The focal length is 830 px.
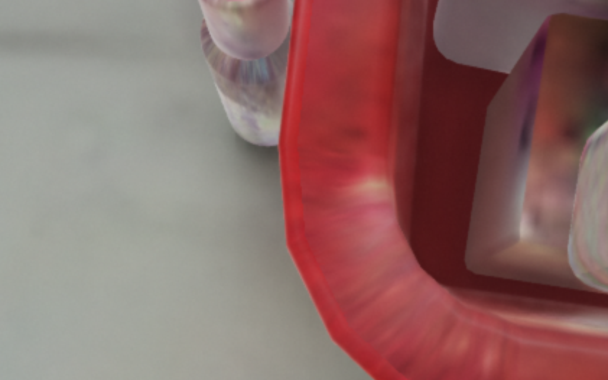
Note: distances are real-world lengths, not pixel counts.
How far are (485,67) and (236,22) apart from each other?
8.1 centimetres

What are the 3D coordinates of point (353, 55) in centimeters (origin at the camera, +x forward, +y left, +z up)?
(12.2, -0.7, 2.0)

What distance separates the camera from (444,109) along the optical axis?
0.202 metres

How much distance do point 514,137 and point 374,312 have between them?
2.18 inches

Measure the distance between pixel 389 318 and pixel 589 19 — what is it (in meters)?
0.068

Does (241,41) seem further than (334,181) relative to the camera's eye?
Yes

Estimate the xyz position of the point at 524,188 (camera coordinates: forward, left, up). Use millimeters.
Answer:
(140, -37, 0)

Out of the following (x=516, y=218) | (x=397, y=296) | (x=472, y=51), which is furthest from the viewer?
(x=472, y=51)

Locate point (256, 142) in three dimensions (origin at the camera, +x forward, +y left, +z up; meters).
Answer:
(0.201, 0.012, 0.011)

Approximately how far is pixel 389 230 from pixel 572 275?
0.062 m

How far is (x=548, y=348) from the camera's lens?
0.371 feet

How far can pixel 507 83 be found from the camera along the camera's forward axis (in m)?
0.174

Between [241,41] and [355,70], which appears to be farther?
[241,41]

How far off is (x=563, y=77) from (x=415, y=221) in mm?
62

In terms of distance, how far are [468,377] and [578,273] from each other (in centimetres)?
3.0

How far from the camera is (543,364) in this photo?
11.3 cm

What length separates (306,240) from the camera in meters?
0.117

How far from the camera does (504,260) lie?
0.518 ft

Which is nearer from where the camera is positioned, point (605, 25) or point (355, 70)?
point (355, 70)

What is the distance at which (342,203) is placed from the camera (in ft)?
0.387

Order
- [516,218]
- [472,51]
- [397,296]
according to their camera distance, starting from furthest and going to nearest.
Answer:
[472,51] → [516,218] → [397,296]

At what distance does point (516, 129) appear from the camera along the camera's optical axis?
154mm

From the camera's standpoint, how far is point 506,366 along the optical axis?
4.44 inches
